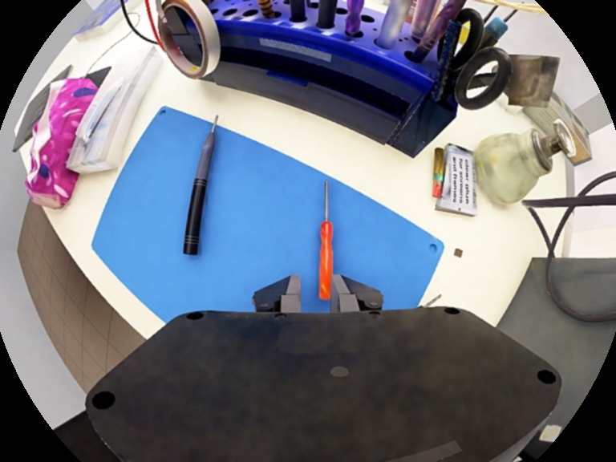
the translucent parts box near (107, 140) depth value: 0.159 meters
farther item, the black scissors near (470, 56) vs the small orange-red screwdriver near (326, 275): the small orange-red screwdriver
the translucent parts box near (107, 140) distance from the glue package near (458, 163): 0.365 meters
